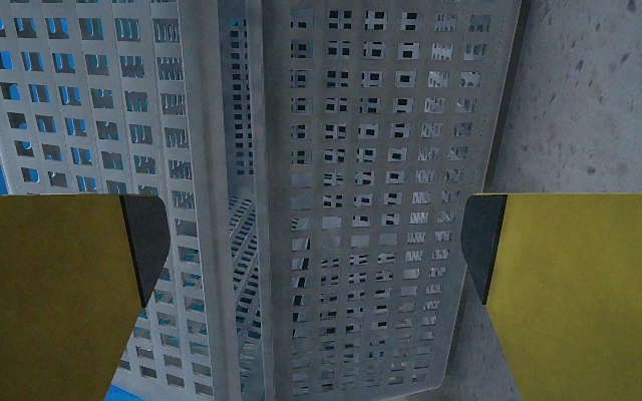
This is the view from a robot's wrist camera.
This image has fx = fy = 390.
1. Checking: how far is point (622, 1) from my camera right now?
10.4 centimetres.
2. Does the white basket at (282, 367) or point (435, 39) sit farther from the camera?
The white basket at (282, 367).
3. What depth would a depth sensor at the camera report for point (443, 89)?
16.0 centimetres.
4. Could you check if point (10, 42) is closer to the camera than 6 centimetres? Write 1 for yes and 0 for no.
0
5. How far off is the white basket at (282, 367) from point (10, 42)?
18.2 centimetres.
